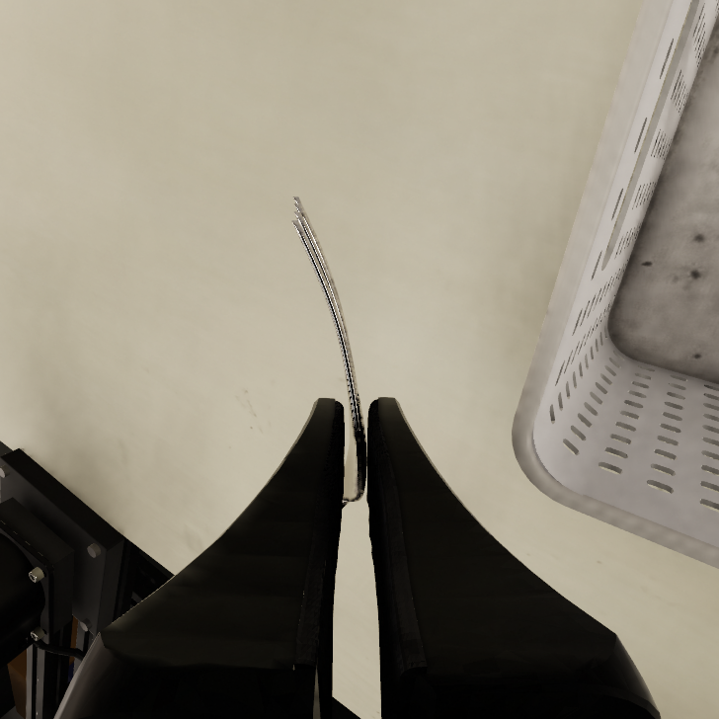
From the camera's viewpoint, the closer of the silver fork located at 315,252 and the surface at 370,313 is the silver fork located at 315,252.
Out of the surface at 291,286 and the surface at 342,584, the one further from the camera is the surface at 342,584.
The camera's distance to the surface at 195,224 is greater than its distance to the surface at 202,623 by 20 cm.
The 3D distance between the surface at 342,584 and the silver fork located at 315,252 comes to 24 cm.
The z-distance from the camera to the surface at 253,496 is 30 cm.
Taking depth into account, the surface at 202,623 and the surface at 526,140 are 17 cm apart.
The surface at 526,140 sits 17 cm from the camera.
The distance from the surface at 195,224 to the surface at 253,496 is 15 cm.
